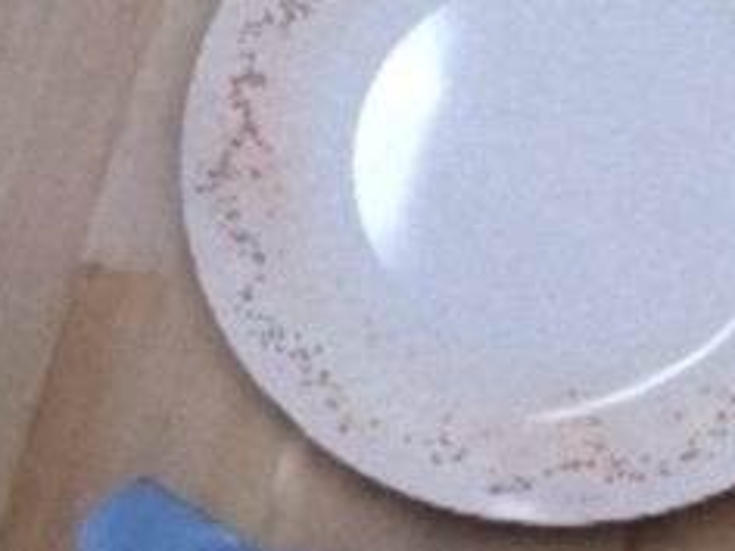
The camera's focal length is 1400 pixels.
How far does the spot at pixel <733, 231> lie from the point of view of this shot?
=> Around 456 millimeters.
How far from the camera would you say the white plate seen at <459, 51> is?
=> It's about 496 millimeters away.
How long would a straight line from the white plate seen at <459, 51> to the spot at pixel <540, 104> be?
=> roughly 35 millimeters
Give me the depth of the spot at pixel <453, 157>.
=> The camera is 484 millimeters from the spot at pixel <453, 157>.
